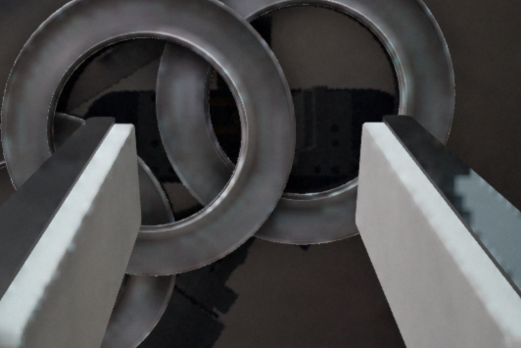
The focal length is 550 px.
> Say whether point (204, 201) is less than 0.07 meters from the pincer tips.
yes
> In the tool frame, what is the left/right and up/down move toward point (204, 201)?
left: 0.009 meters and down: 0.022 meters
